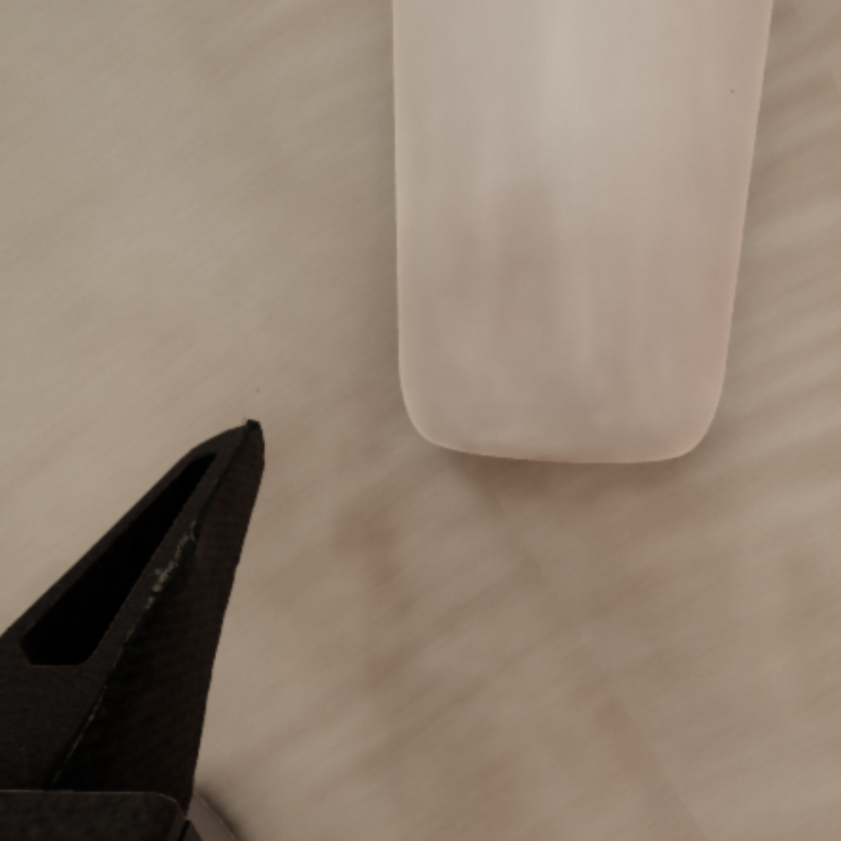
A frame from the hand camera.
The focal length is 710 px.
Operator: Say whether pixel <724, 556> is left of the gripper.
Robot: nope
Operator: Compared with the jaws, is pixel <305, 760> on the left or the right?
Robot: From what I can see, left.
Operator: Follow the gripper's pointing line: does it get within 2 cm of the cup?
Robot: nope
